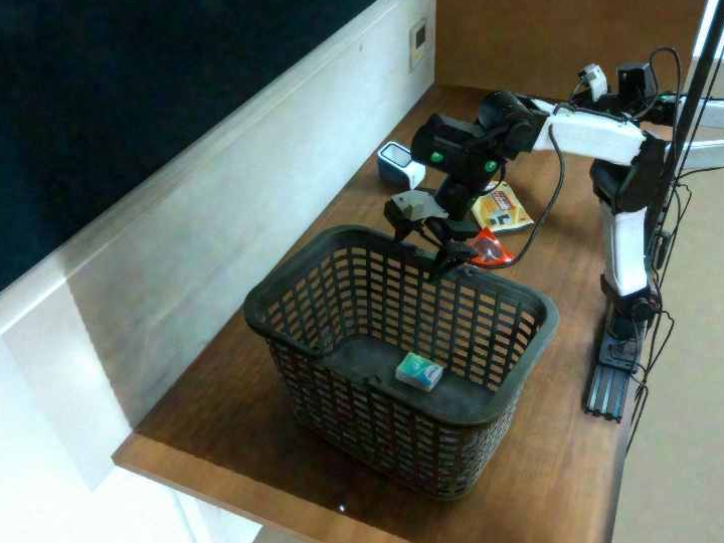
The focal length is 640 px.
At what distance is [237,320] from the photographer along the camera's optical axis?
1.38m

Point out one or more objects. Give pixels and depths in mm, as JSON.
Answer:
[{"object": "green tissue pack", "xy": [417, 371], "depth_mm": 1167}, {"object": "grey plastic basket", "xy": [442, 419], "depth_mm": 812}, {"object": "white rounded box", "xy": [402, 176], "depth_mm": 1704}]

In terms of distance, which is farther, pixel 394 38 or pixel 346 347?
pixel 394 38

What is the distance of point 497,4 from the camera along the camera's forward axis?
6.609 ft

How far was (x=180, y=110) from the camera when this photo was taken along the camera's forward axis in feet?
3.73

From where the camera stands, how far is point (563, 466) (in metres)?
1.07

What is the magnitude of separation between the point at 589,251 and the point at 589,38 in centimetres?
83.0

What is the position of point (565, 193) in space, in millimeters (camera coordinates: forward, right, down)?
(1686, 535, -205)

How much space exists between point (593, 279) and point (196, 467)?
0.92 m

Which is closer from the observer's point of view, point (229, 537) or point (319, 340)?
point (319, 340)

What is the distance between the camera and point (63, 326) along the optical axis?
37.65 inches

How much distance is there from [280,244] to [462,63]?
1073mm

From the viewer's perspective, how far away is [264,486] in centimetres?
106.6

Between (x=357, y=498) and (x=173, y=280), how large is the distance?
50.2 cm

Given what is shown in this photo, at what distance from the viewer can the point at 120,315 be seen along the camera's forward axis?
106.3 centimetres

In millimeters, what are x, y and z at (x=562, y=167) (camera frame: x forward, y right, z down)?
(862, 270, -140)

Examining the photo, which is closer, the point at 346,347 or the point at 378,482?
the point at 378,482

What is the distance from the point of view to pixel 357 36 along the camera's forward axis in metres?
1.63
